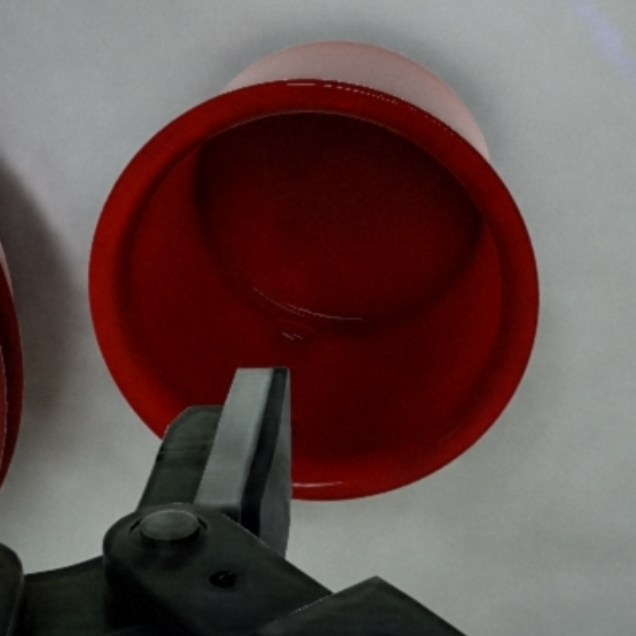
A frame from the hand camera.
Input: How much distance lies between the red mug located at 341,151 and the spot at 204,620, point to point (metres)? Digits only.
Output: 0.230
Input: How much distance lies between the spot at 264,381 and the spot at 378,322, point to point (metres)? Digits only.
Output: 0.190
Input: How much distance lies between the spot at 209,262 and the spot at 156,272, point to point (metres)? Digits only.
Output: 0.045
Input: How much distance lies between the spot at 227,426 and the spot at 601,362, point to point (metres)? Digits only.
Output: 0.224
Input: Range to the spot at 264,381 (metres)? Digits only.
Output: 0.147
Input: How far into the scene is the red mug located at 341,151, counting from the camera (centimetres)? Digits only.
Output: 32.0
